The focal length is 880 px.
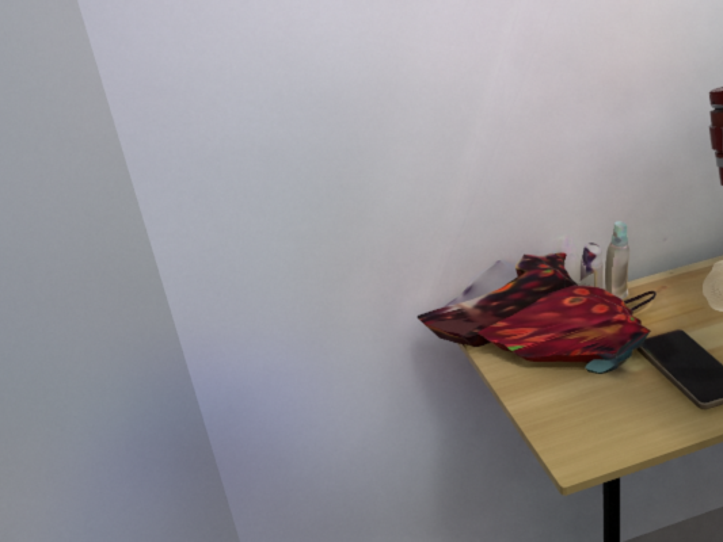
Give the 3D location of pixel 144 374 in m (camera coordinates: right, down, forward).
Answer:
(-0.353, 0.169, 1.432)

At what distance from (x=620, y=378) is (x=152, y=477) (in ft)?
2.633

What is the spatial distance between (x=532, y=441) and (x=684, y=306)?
1.369 ft

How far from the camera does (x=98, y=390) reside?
1420mm

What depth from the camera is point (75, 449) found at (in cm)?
145.7

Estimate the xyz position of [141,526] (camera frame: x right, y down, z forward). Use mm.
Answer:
(-392, 456, 1568)

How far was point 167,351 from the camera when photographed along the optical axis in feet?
4.675

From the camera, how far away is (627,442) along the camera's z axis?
1.228 m

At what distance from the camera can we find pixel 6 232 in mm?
1261

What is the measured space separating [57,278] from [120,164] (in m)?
0.203

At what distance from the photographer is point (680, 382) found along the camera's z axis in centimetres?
129.8

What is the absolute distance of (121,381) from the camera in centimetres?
142.5

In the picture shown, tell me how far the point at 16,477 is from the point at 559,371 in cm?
90.0

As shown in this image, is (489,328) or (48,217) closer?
(48,217)

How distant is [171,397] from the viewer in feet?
4.810

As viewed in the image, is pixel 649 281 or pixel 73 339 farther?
pixel 649 281

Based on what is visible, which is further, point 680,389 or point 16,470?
point 16,470

